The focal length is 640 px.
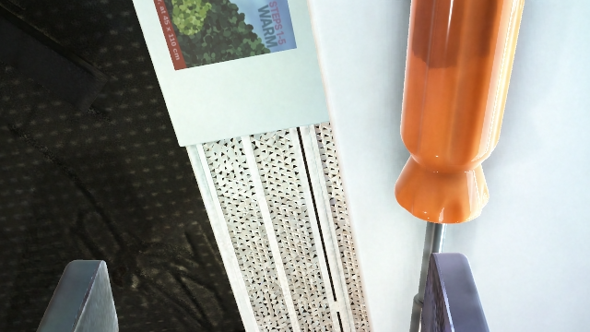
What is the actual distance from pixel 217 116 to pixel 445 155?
23.7cm

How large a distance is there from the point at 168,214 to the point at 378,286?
0.968 meters

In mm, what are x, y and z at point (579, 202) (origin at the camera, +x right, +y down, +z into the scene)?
(102, 13, 231)

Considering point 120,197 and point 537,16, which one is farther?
point 120,197

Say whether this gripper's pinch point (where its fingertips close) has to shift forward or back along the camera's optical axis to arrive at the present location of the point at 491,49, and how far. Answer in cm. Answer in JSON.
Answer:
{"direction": "forward", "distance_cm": 3.8}

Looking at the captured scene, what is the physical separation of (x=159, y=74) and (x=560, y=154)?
0.812ft

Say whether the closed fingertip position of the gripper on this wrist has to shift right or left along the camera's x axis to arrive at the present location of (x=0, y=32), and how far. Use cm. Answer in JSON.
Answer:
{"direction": "left", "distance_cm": 43.3}

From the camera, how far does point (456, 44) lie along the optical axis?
170 mm

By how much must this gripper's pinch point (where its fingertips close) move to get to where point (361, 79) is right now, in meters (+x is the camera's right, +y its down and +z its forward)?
(0.027, -0.051, 0.075)

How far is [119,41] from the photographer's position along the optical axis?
39.96 inches

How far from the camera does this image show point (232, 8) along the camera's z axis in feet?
1.206

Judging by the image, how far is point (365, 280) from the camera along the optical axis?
0.821 feet

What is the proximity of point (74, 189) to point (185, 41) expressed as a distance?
2.817 feet

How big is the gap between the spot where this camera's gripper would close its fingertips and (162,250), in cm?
112.8

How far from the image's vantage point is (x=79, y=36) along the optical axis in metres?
1.012

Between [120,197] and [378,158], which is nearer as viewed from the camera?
[378,158]

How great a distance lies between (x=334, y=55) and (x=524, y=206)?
0.297ft

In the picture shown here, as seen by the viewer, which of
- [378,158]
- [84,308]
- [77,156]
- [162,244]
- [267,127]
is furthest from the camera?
[162,244]

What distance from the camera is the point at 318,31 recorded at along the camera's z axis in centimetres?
20.0

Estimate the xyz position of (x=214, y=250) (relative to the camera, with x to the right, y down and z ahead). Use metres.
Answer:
(-0.154, 0.161, 1.220)

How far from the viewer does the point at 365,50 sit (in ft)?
0.664

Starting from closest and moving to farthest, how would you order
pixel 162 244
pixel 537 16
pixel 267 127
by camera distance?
pixel 537 16 → pixel 267 127 → pixel 162 244

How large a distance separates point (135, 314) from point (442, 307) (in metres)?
1.280

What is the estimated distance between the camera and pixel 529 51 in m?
0.202

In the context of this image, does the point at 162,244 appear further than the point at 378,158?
Yes

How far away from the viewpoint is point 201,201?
1.164 metres

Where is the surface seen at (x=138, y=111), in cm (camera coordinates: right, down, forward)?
(-26.3, -9.2, 107.6)
